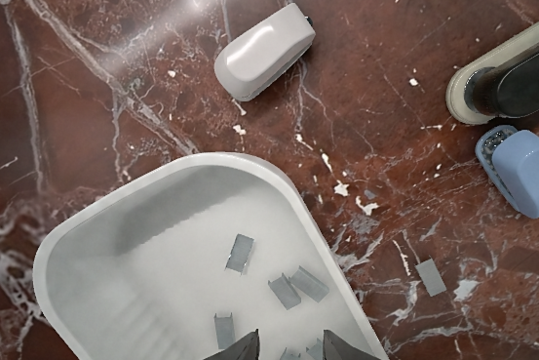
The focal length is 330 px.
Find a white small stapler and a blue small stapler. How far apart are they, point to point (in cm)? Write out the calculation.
White small stapler: at (240, 68), depth ≈ 17.0 cm
Blue small stapler: at (530, 185), depth ≈ 19.0 cm
Gap in the image plane ≈ 17.7 cm
Depth gap = 19.0 - 17.0 = 2.0 cm
Straight-line distance = √(gap in the image plane² + depth gap²) = √(17.7² + 2.0²) = 17.8 cm
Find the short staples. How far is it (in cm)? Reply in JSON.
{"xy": [428, 274], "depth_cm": 23.8}
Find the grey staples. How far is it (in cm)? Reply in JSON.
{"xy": [241, 254], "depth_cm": 24.1}
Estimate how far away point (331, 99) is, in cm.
21.2
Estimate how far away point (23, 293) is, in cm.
26.1
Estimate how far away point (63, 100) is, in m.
0.218
